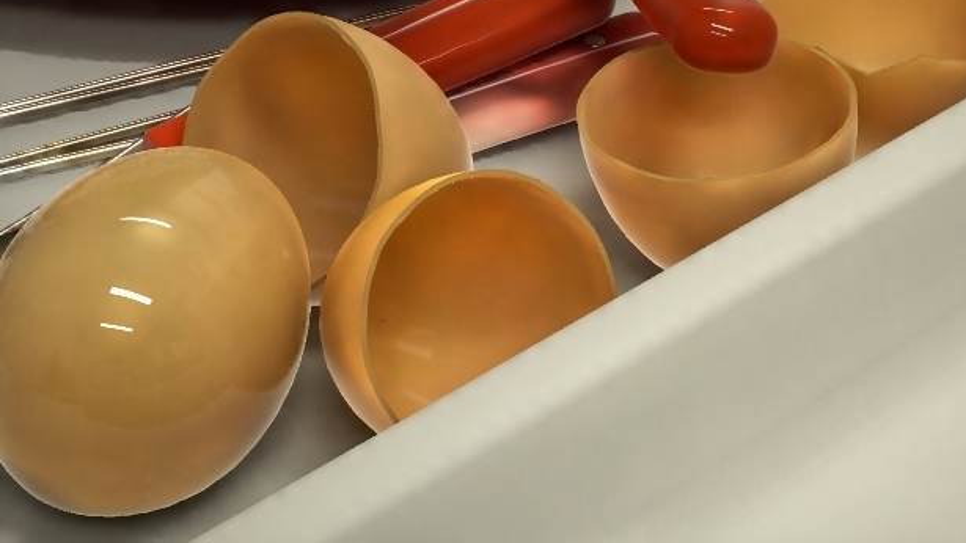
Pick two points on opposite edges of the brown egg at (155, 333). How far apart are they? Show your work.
Actual size: about 5.3 cm
Endpoints: (155, 149), (155, 510)
Apparent size = 510 - 149 = 361 px
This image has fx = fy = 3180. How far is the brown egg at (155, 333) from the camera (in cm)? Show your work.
Depth = focal length * actual size / apparent size = 3180 * 5.3 / 361 = 46.7 cm
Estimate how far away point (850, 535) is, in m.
0.46
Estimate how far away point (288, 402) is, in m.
0.49
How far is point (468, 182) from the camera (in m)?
0.47
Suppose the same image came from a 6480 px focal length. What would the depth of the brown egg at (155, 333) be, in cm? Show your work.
Depth = focal length * actual size / apparent size = 6480 * 5.3 / 361 = 95.1 cm
